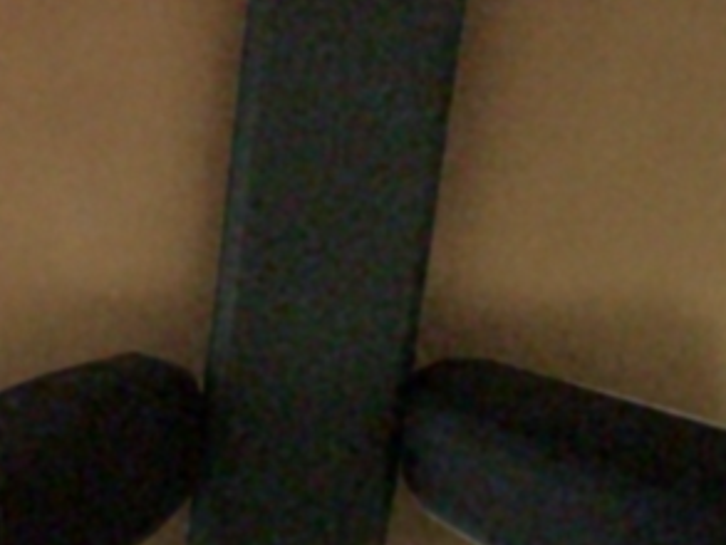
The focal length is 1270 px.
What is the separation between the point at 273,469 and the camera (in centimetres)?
12.1

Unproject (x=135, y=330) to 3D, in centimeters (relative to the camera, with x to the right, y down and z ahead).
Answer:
(-2.6, 0.7, 14.4)

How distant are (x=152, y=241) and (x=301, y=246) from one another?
3.1 centimetres

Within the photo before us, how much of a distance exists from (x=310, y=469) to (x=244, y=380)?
1.1cm

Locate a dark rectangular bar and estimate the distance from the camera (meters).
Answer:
(286, 452), 0.120 meters

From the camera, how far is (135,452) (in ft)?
0.363

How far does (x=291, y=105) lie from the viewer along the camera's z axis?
0.115 meters

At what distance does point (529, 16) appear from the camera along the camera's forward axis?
0.448 ft

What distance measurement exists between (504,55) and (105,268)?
0.050 meters

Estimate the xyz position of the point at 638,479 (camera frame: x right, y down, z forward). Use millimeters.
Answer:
(21, 16, 99)

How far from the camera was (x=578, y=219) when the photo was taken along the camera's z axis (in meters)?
0.140

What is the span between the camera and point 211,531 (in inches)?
4.78

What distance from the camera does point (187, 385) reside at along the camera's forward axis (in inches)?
4.67

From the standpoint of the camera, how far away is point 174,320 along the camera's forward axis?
0.143 metres
